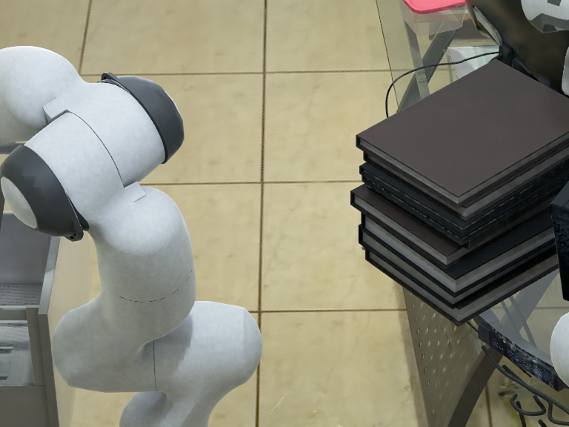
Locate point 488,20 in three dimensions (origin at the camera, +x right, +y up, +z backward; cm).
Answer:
(34.5, 32.6, -333.4)

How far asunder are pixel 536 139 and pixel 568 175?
8.7cm

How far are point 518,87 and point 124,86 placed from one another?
1011mm

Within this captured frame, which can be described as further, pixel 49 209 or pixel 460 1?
pixel 460 1

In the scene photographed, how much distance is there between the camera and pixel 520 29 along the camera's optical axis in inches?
126.30

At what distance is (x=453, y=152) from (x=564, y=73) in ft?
0.86

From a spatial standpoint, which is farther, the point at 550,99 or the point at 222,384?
the point at 550,99

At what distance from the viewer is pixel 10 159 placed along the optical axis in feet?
7.08

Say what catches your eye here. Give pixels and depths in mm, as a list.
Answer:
- black bound folder (458,227): 2878 mm
- food tub (449,21): 3618 mm
- brown bound volume (484,113): 2996 mm

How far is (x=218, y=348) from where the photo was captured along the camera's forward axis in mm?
2379

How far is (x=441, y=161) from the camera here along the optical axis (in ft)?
9.51

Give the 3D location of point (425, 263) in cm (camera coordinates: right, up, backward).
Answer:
(21.1, -7.5, -295.1)

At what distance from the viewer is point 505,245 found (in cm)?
295.3

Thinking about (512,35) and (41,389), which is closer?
(41,389)

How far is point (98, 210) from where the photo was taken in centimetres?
217.3

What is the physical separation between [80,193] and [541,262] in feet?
3.60

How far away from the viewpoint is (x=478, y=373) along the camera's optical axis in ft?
11.08

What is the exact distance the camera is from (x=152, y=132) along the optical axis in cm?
218.4
